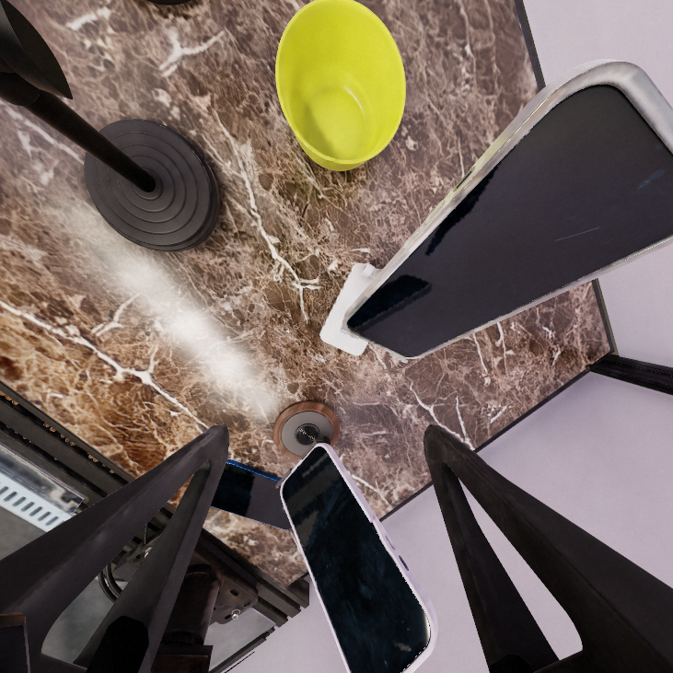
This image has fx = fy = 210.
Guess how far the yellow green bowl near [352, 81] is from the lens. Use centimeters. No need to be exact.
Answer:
21 centimeters
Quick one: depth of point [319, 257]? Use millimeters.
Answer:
254 millimeters
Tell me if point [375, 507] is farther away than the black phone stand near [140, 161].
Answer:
yes
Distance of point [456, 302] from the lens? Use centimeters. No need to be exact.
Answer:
12 centimeters
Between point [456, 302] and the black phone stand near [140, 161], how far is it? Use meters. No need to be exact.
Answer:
0.30 meters
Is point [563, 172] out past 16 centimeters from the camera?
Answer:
no
